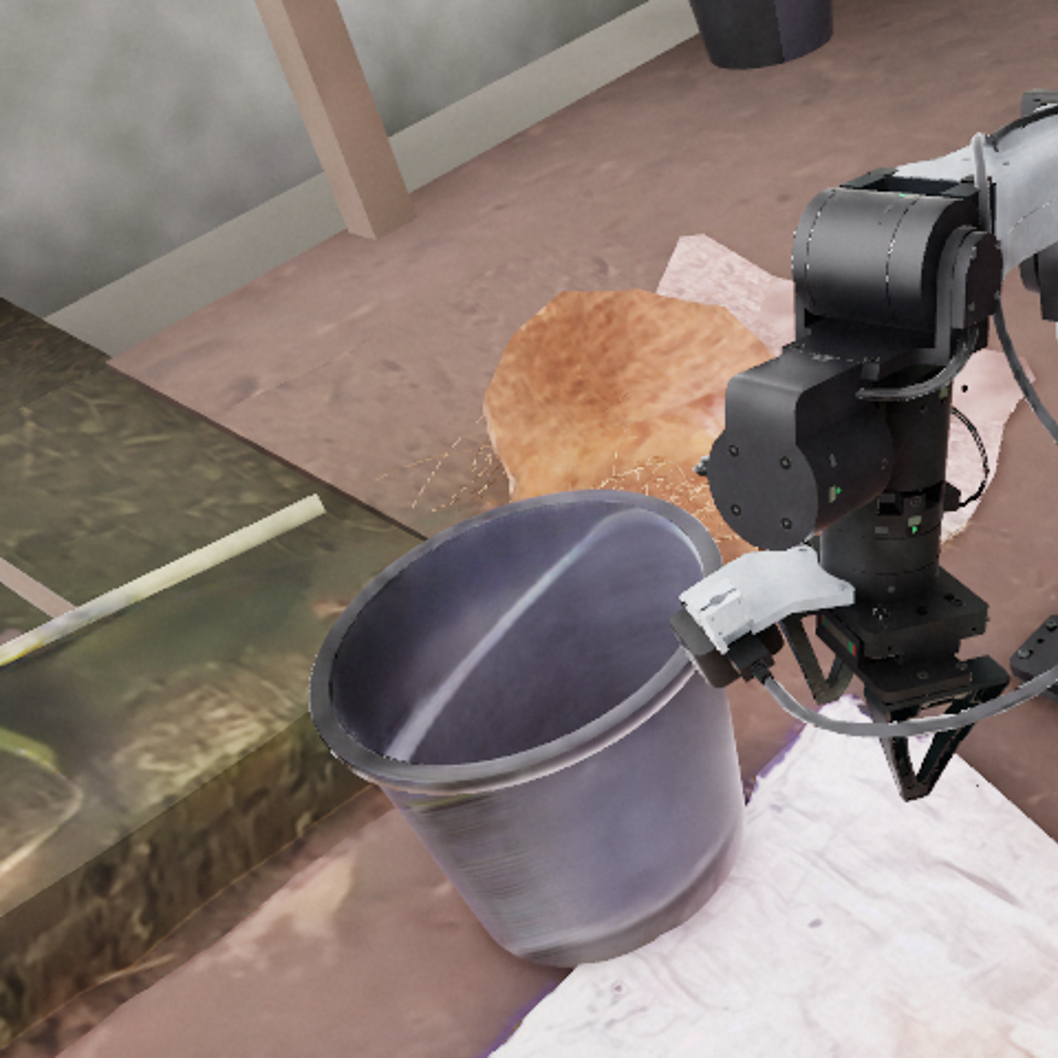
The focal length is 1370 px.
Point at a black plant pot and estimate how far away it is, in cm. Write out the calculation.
Location: (503, 666)
Endpoints: (429, 537), (727, 879)
Span in the image = √((727 − 429)² + (879 − 537)²) = 454 px
Actual span ≈ 32.2 cm
Distance = focal length × actual span ÷ span in the image = 1370 × 32.2 ÷ 454 = 97.2 cm
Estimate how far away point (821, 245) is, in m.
0.587
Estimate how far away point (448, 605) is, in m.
1.001
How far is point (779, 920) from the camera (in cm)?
94.7
